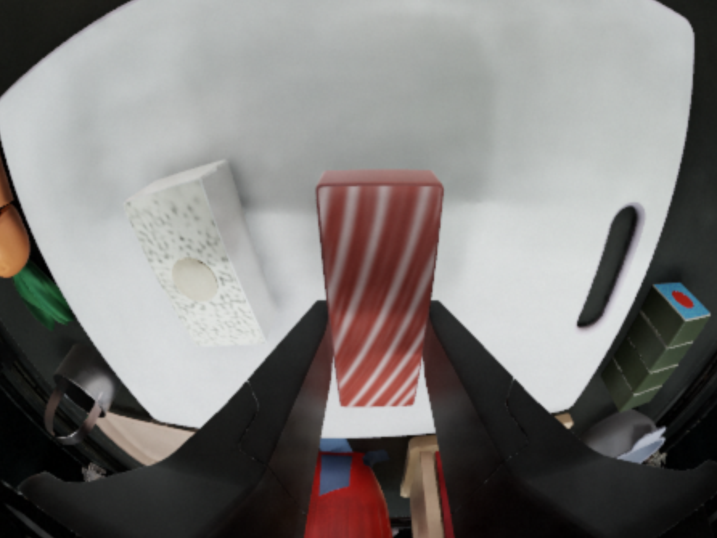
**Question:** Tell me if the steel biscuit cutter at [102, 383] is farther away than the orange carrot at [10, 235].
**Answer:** Yes.

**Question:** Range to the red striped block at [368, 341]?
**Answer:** Roughly 8.1 centimeters.

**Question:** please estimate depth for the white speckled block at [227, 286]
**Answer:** Roughly 10.8 centimeters.

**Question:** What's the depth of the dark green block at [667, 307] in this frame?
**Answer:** Roughly 12.3 centimeters.

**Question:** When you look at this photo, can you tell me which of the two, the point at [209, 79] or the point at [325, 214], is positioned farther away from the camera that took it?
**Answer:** The point at [209, 79].

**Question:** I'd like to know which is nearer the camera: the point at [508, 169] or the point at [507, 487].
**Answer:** The point at [507, 487].

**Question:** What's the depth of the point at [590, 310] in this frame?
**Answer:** Roughly 15.1 centimeters.

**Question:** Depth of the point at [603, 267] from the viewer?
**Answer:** Roughly 13.4 centimeters.

